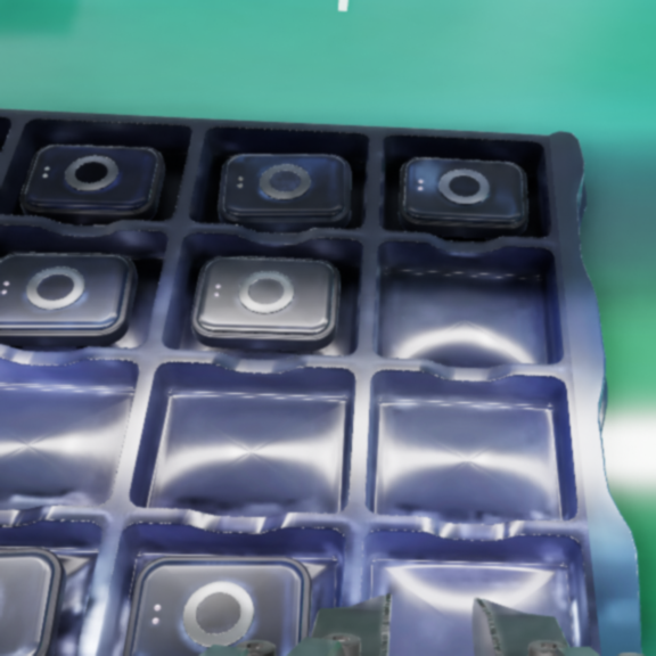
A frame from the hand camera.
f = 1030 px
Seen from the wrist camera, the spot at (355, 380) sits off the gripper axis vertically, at 4.1 centimetres up.
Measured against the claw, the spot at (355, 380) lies left.
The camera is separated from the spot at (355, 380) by 34.6 centimetres.
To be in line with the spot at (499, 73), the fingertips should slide 3.8 centimetres right.
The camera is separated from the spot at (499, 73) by 48.9 centimetres.
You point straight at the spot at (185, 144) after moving 9.8 centimetres left and 13.2 centimetres up.
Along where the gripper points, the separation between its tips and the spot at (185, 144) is 20.8 centimetres.
